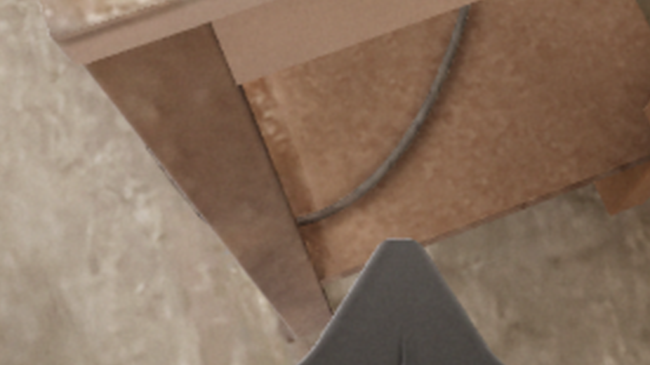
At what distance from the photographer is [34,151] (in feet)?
3.151

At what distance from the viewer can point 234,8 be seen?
0.272 m

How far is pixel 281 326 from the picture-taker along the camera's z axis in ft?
2.958

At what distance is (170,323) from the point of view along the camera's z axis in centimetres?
90.9

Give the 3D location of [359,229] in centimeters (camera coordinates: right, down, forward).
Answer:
(2.5, 3.3, 71.5)

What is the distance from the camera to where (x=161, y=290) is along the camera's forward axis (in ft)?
3.010

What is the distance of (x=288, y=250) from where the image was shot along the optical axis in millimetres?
568

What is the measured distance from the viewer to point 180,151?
0.362 m

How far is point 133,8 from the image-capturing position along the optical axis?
0.848ft

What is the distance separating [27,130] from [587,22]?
535mm

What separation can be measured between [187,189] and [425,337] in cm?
32.6

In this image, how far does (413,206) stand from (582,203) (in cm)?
26.2

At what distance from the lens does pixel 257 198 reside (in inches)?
17.80

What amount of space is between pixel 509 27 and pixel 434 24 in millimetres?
58

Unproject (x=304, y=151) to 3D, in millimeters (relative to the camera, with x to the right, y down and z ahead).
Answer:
(-14, -23, 733)

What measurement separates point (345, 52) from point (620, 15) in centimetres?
21.4

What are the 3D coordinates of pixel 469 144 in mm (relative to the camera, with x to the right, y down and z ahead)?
(107, -28, 726)

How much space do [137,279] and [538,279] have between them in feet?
1.185
